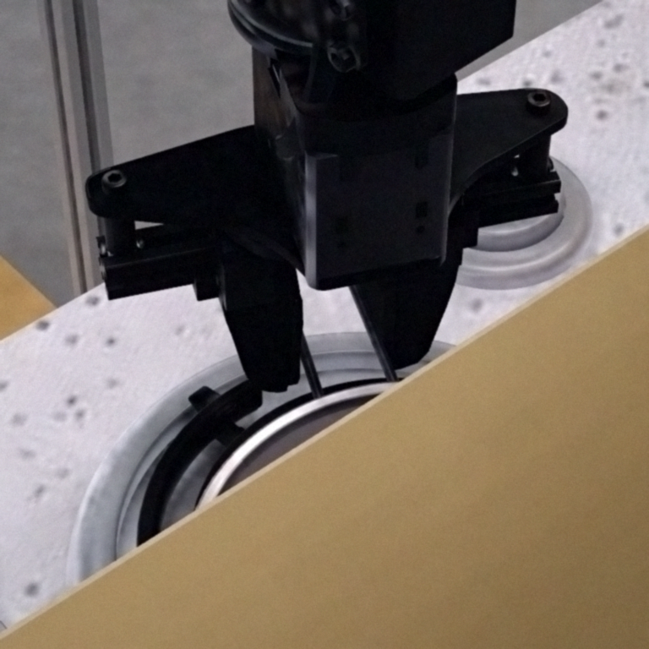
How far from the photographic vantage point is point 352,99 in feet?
1.206

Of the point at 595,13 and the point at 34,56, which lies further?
the point at 34,56

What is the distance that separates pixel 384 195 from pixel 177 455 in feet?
0.357

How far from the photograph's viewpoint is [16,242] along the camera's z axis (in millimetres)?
1404

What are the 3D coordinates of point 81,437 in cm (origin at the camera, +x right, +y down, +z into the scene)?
(-5.9, 2.7, 49.1)

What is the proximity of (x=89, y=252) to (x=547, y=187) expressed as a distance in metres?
0.585

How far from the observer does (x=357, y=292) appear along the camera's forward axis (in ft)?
1.521

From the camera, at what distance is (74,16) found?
2.970 feet

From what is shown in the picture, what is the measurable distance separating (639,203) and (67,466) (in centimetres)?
17.2

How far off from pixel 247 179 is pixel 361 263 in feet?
0.114

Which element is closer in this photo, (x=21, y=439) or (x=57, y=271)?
(x=21, y=439)

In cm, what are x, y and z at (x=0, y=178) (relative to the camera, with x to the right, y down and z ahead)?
(-23.2, -10.4, 144.7)

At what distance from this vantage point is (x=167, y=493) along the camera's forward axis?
460mm

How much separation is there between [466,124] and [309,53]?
5.9cm

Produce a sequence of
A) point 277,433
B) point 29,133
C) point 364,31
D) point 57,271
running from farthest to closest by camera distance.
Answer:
point 29,133 > point 57,271 > point 277,433 > point 364,31

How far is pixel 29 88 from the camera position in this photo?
1514 millimetres

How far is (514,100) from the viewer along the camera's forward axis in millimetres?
429

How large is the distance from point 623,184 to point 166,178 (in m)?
0.180

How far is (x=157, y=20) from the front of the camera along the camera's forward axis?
1.568 meters

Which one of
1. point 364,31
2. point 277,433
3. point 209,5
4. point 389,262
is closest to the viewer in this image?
point 364,31

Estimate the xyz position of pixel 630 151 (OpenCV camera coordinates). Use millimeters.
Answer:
(85, -48, 560)

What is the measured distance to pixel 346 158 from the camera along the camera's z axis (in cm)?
37.1

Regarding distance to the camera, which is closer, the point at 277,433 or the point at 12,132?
the point at 277,433
